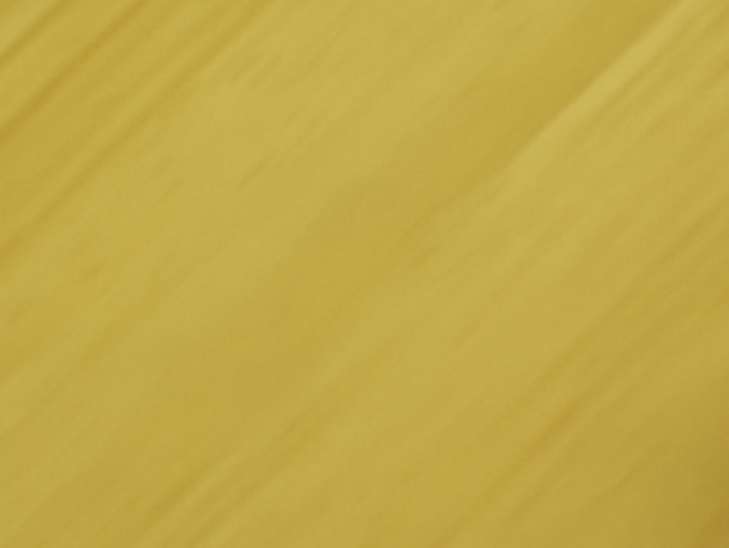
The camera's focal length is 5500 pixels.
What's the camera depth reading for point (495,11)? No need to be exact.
Approximately 0.69 m.
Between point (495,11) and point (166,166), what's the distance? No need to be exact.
It comes to 0.05 m.
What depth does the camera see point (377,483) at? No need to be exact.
Looks like 0.65 m.
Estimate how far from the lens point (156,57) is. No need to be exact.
Point (156,57) sits about 0.70 m away.
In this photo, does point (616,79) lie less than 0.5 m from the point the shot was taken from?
No
